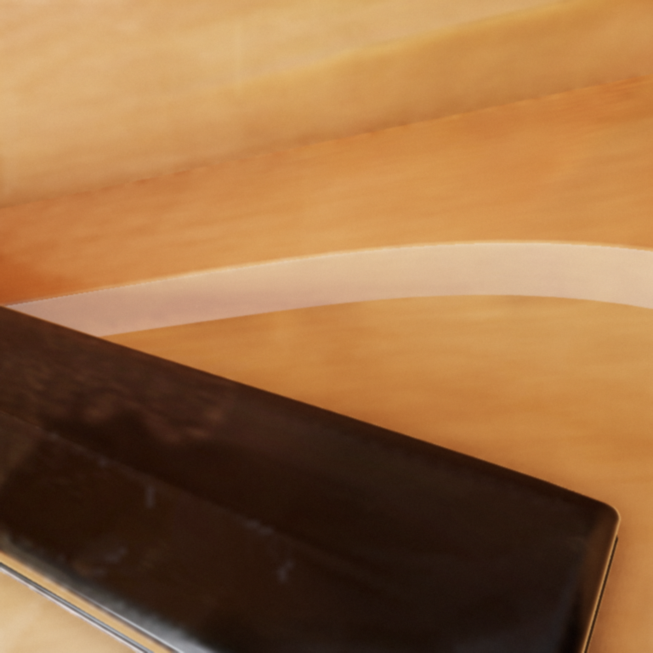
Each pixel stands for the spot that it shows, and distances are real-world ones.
Q1. Now find how far pixel column 550, row 643 is from pixel column 184, row 467.
A1. Pixel column 184, row 467 and pixel column 550, row 643 are 2.3 inches apart.

Q2. How far away from the viewer does pixel column 173, row 563 sit?
A2. Measured from the camera, pixel column 173, row 563 is 3.8 inches away.

Q3. How far does the camera sit from pixel column 377, row 592?
A3. The camera is separated from pixel column 377, row 592 by 3.3 inches.

Q4. Any idea how far pixel column 173, row 563 is from pixel column 377, row 592?
A4. The distance from pixel column 173, row 563 to pixel column 377, row 592 is 1.3 inches.

Q5. Does pixel column 80, row 534 lie beyond 6.9 inches of the camera? Answer yes or no.
A5. no

Q6. does the camera sit more than 3.5 inches from pixel column 107, row 376
Answer yes or no.
A6. yes

Q7. the depth at pixel column 184, row 467?
A7. The depth of pixel column 184, row 467 is 4.0 inches.

Q8. what is the distance from camera to pixel column 104, row 519 minus the distance to pixel column 550, row 643
A8. From the viewpoint, pixel column 104, row 519 is farther than pixel column 550, row 643 by approximately 1.0 inches.

